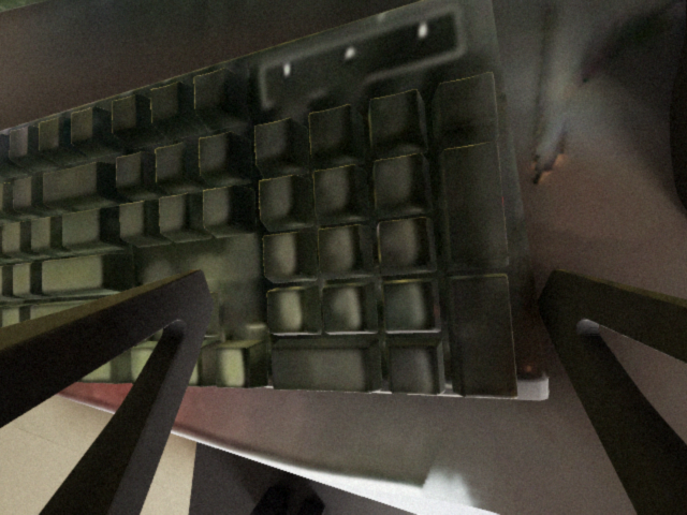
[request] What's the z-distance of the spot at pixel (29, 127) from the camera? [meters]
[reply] 0.131 meters.
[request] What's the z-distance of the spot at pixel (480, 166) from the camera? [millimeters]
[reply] The camera is 78 millimeters from the spot at pixel (480, 166).
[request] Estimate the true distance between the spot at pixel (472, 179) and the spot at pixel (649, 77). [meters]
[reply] Roughly 0.075 meters in a straight line.
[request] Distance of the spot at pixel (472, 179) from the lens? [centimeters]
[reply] About 7.8 centimeters.
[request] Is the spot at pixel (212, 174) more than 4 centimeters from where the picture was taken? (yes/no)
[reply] Yes
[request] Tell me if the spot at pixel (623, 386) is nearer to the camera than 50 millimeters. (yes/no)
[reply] No
